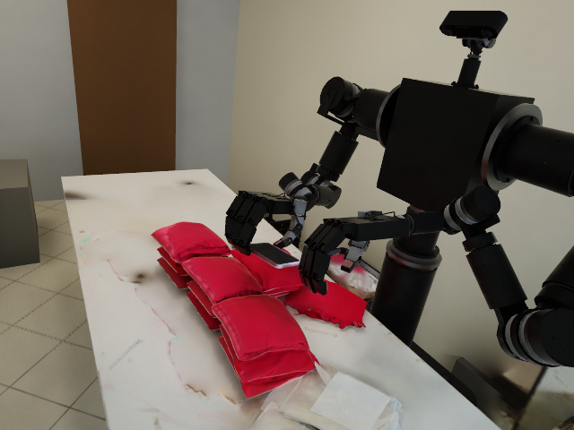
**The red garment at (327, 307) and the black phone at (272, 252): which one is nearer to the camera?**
black phone

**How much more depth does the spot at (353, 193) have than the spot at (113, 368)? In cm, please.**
169

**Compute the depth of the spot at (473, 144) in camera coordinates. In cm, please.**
93

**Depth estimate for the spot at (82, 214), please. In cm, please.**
158

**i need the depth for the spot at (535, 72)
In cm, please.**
157

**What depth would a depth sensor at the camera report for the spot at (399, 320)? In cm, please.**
124

